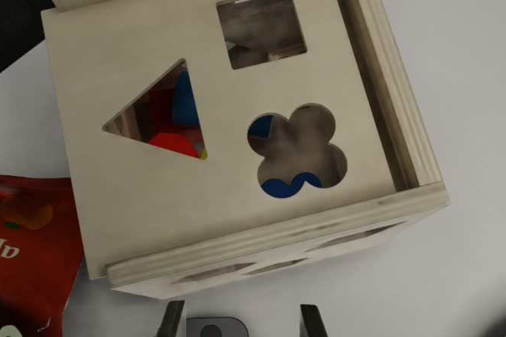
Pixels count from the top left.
Measured against the claw, the spot at pixel (382, 264) lies right.
Measured against the claw, the spot at pixel (13, 232) lies left.
The fingertips would draw level with the spot at pixel (13, 232) after a forward move of 4 inches.
Looking down the gripper's axis, the fingertips are behind the spot at pixel (382, 264) by 6 inches.
